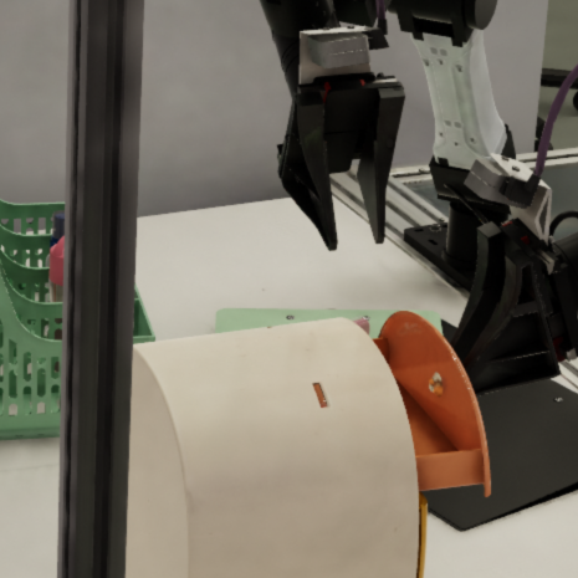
In this photo, of the surface at (x=31, y=430) and the white storage box near (x=256, y=537), the more distant one is the surface at (x=31, y=430).
From the lens, the surface at (x=27, y=336) is about 2.07 meters away.
The z-distance from the camera to the surface at (x=569, y=369) is 2.31 meters.
The distance between the lens and the surface at (x=490, y=188) is 1.70 meters.
The image puts the surface at (x=343, y=290) at a depth of 2.44 meters.
The surface at (x=362, y=158) lies at roughly 1.94 meters from the camera.
